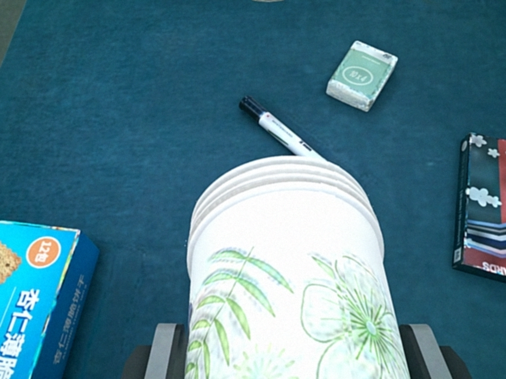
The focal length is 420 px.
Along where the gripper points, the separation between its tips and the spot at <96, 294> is 6.9in.
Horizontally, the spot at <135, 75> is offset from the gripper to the left.
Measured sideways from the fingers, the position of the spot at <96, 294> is 5.8in left.
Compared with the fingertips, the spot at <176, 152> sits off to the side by 3.5in left.
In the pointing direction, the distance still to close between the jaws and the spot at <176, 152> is 12.1in.
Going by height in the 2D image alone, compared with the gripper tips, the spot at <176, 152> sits higher.
